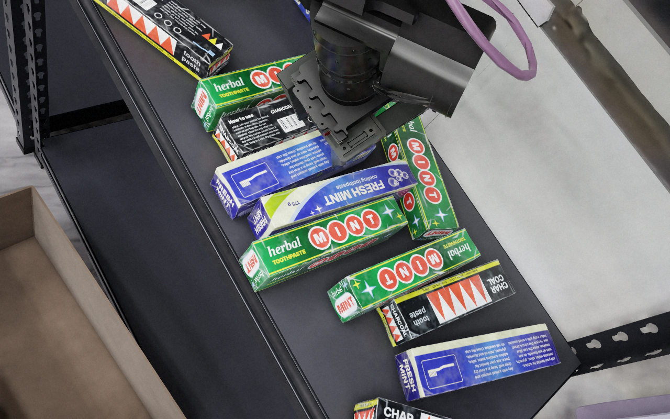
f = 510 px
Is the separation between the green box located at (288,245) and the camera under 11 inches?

No

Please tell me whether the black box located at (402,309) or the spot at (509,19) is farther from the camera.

The black box located at (402,309)

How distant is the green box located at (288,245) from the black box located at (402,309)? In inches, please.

Around 5.4 inches

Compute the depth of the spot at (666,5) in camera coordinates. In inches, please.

Around 19.4 inches

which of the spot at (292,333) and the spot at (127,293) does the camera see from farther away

The spot at (127,293)

